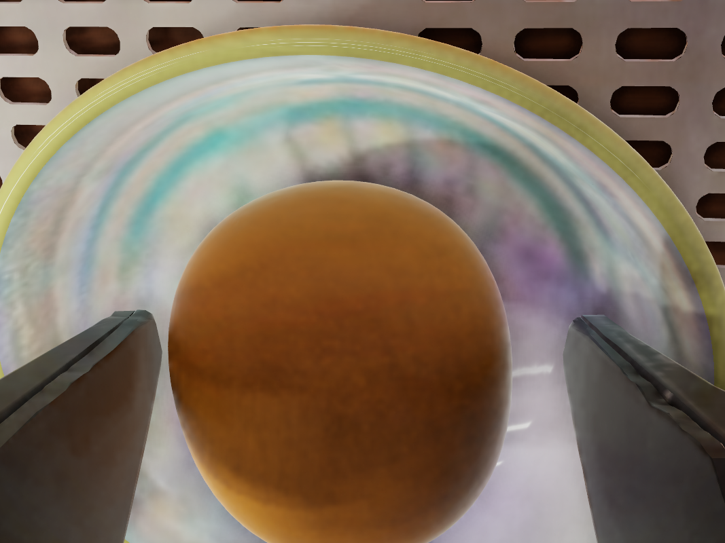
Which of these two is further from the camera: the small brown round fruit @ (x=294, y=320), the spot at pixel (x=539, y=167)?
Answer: The spot at pixel (x=539, y=167).
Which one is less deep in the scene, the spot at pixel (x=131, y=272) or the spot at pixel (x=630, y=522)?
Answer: The spot at pixel (x=630, y=522).
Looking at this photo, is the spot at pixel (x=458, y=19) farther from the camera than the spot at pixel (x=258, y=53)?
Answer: Yep.
